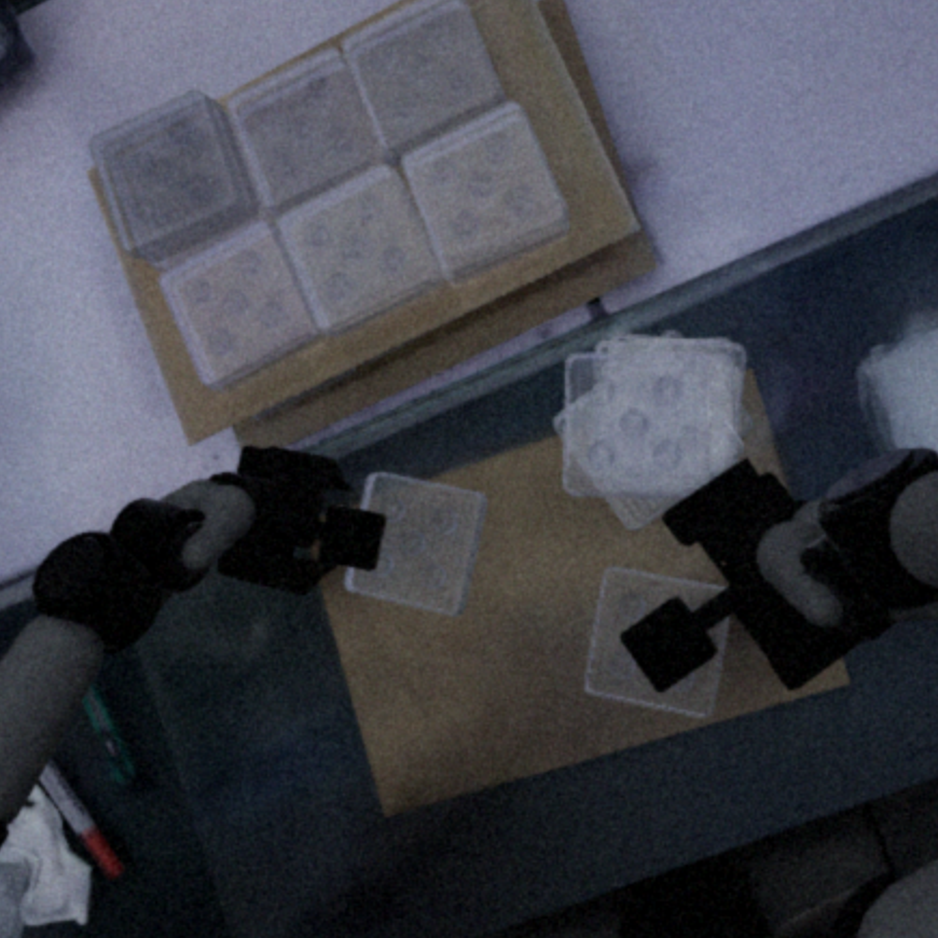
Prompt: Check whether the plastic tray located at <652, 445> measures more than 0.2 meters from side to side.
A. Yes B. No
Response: B. No

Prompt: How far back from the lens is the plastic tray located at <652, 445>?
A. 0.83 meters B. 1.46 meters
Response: A. 0.83 meters

